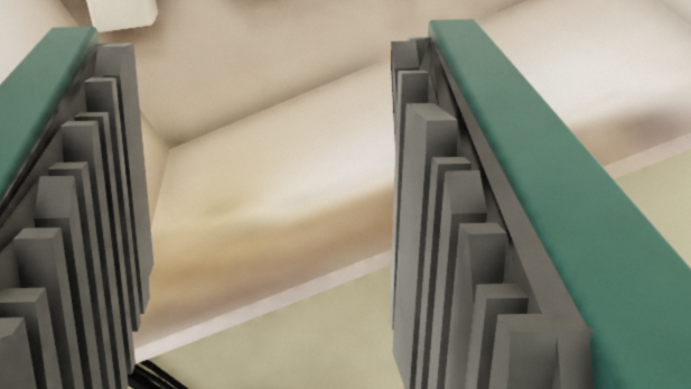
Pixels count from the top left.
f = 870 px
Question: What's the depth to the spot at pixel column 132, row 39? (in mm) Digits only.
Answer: 149

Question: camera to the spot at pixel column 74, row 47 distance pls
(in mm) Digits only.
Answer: 69

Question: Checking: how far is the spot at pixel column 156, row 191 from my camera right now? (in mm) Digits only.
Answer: 145

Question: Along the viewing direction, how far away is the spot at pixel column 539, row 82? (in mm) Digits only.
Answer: 126

